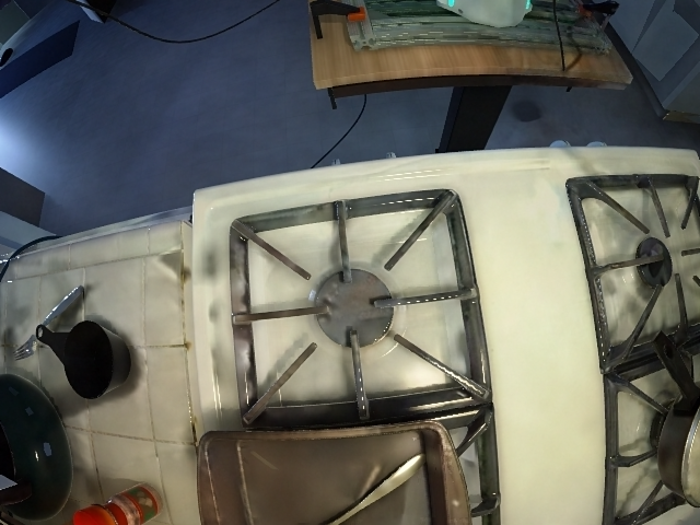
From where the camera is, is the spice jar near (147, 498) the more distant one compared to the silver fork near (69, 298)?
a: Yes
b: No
b
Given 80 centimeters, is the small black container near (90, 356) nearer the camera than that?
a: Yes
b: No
a
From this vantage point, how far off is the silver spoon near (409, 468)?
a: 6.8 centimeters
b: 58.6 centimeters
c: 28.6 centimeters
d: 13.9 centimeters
c
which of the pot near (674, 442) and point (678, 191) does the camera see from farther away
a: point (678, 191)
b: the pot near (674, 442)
a
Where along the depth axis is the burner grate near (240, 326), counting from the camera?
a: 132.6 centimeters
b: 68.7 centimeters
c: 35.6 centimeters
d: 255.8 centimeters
c
